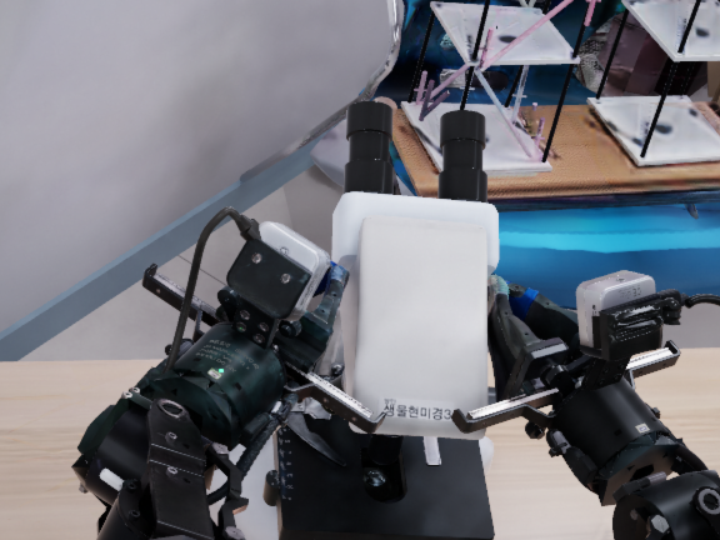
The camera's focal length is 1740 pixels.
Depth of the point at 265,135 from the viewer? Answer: 2.68 m
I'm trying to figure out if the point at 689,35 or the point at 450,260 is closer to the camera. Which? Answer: the point at 450,260
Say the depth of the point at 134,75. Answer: 2.26 m
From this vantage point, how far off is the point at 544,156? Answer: 2.18 m
